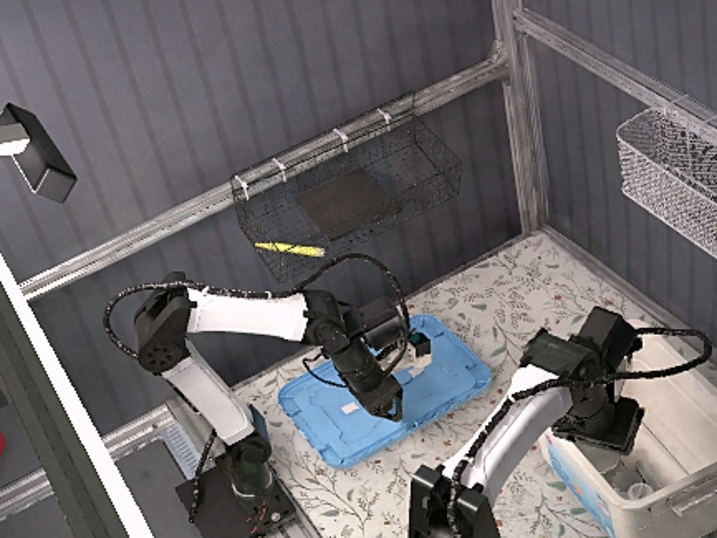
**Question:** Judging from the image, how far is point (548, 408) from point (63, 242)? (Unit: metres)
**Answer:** 0.93

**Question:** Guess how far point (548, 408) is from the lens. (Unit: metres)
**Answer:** 1.42

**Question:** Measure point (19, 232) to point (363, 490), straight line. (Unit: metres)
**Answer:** 0.70

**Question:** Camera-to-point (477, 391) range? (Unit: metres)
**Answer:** 2.10

